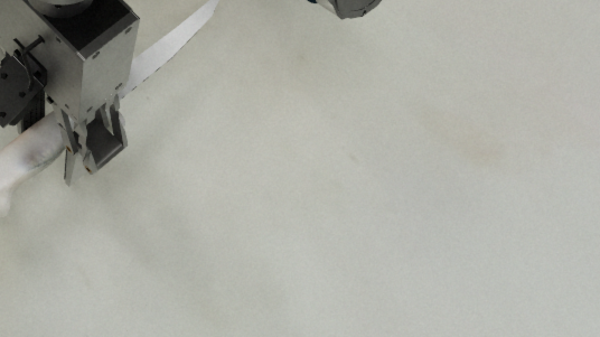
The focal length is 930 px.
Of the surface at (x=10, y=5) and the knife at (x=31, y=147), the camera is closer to the surface at (x=10, y=5).
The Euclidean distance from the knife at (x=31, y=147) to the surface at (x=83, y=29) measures 8.0 in.
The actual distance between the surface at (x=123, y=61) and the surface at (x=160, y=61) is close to 8.7 in.
